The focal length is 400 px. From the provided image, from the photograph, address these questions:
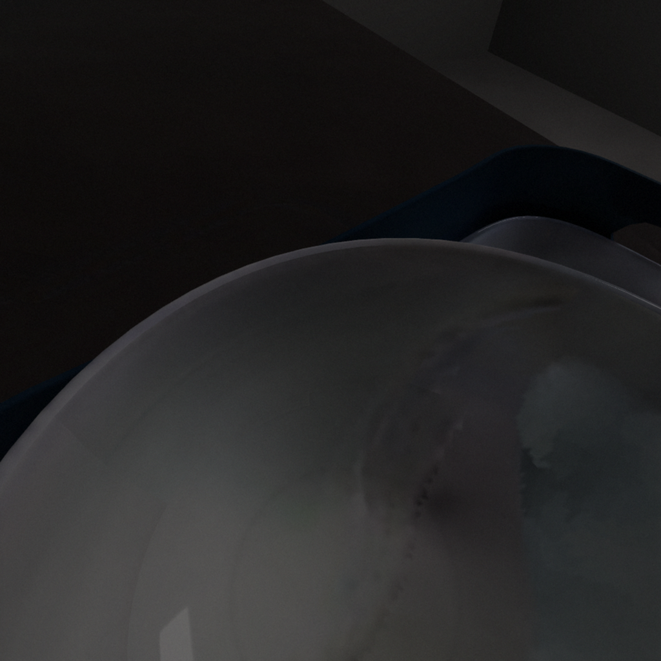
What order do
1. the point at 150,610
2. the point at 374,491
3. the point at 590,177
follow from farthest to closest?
the point at 590,177 > the point at 374,491 > the point at 150,610

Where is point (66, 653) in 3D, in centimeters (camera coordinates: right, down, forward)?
(-4.0, 4.9, 6.1)

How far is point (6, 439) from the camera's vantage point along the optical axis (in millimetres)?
88

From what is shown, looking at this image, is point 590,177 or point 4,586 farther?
point 590,177

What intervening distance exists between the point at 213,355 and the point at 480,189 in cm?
13.5

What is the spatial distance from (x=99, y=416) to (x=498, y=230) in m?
0.161

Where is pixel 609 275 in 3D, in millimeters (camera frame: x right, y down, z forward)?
(116, -23, 166)

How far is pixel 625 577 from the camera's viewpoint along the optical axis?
72 mm

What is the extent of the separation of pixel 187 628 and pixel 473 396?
0.076m

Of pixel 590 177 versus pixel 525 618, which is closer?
pixel 525 618

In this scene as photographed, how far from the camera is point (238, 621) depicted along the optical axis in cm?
7.9

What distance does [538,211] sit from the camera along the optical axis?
0.183 meters

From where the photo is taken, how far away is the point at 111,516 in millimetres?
73

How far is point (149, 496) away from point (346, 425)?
1.84 inches

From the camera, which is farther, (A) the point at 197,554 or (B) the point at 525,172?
(B) the point at 525,172

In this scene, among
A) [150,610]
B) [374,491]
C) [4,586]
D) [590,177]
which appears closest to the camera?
[4,586]

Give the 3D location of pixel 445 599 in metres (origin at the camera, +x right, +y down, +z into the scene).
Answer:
(0.024, 0.055, 0.082)

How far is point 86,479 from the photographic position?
6.7 centimetres

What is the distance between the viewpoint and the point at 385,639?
78 millimetres

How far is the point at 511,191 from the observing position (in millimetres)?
176

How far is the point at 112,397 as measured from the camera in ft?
0.214
